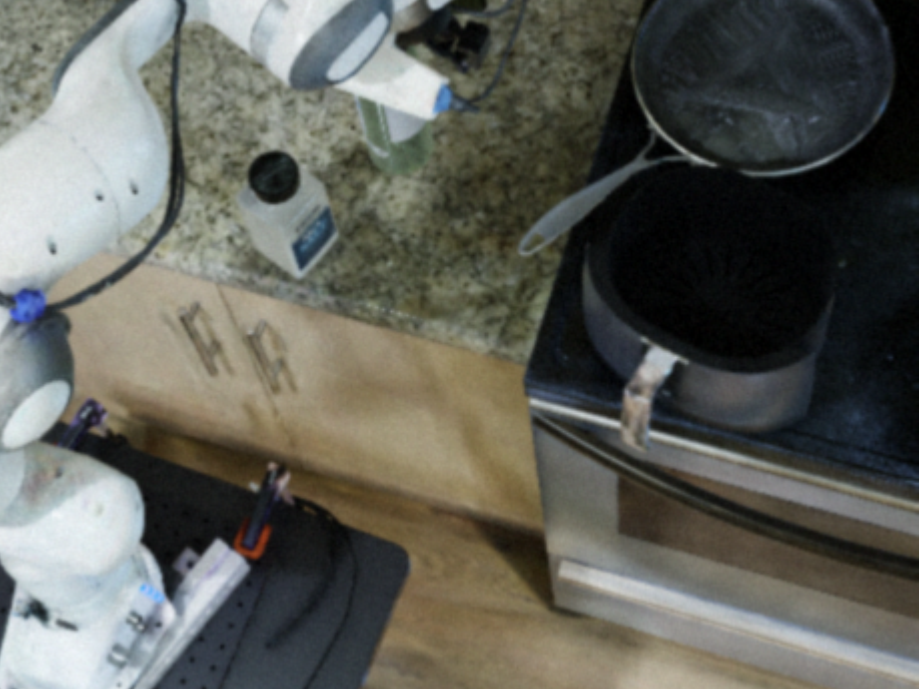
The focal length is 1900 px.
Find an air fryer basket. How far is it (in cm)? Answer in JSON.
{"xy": [743, 407], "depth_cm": 185.2}
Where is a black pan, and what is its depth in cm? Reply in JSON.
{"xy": [809, 85], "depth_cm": 204.7}
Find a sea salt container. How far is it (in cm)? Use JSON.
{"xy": [303, 215], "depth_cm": 202.7}
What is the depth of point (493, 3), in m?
2.23
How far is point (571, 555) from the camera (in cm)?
253.4
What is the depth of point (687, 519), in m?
2.21
